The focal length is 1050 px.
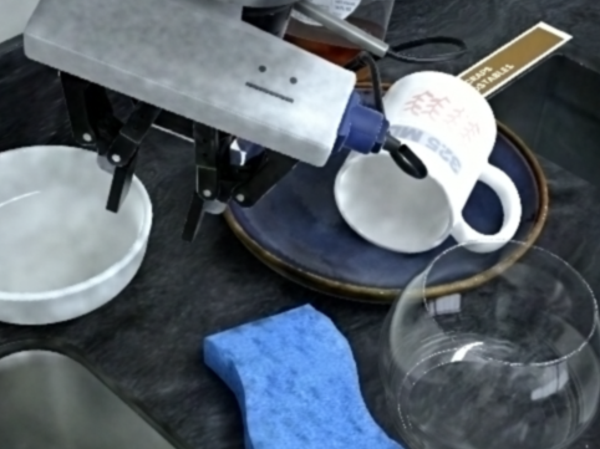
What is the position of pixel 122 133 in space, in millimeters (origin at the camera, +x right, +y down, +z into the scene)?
(-93, -48, 551)

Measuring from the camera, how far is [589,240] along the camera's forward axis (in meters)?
0.721

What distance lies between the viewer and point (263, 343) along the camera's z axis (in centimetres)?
60.2

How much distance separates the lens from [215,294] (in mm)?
664

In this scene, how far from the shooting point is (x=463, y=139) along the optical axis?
66.4 cm

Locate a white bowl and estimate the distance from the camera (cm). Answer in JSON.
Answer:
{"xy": [62, 253], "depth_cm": 67.3}

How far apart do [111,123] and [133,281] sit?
0.436 feet

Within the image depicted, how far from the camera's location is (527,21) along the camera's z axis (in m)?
0.926

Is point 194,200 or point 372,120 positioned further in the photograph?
point 194,200

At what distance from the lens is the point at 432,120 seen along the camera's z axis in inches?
26.00

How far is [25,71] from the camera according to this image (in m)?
0.692

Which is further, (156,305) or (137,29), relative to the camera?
(156,305)

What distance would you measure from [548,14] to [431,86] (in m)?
0.301

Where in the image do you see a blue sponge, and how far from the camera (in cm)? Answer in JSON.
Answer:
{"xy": [325, 428], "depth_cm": 56.2}

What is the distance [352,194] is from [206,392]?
17.1 centimetres

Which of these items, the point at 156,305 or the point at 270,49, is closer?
the point at 270,49

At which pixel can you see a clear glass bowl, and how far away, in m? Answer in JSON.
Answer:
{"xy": [466, 399], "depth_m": 0.515}

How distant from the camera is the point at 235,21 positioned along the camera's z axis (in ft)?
1.457

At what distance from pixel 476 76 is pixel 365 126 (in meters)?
0.453

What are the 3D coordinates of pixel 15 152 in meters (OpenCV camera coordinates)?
(-0.184, -0.047, 0.674)
